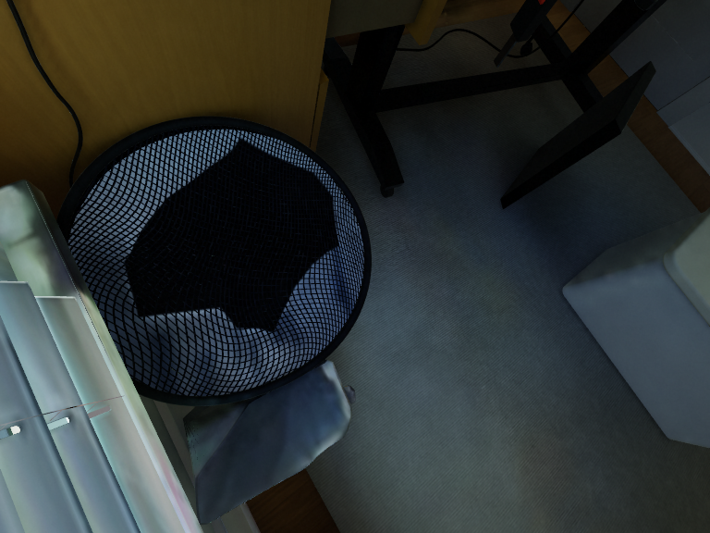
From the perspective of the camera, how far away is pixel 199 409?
0.545 m

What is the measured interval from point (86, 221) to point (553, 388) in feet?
4.054

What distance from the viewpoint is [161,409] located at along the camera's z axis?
21.54 inches

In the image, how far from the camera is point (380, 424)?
797 mm

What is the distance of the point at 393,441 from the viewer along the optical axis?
79.2cm

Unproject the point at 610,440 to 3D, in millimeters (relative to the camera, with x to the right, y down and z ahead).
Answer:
(833, 568, 957)

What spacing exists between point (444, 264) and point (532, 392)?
494mm

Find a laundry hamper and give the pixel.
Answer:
[82, 185]

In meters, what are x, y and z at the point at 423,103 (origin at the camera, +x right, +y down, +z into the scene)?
(0.250, -0.593, 1.068)

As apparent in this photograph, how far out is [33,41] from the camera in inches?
10.11

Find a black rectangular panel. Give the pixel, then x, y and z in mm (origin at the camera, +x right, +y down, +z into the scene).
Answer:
(536, 171), at (629, -328, 1017)

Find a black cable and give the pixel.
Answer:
(18, 17)

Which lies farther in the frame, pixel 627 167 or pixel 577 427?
pixel 627 167

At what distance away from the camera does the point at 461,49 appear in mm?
1392

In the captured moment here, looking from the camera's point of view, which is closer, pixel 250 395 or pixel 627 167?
pixel 250 395

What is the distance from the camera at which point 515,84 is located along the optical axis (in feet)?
3.923

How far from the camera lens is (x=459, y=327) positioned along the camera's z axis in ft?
3.103

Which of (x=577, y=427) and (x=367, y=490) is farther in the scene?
(x=577, y=427)

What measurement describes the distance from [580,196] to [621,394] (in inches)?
31.40

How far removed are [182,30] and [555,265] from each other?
1277mm
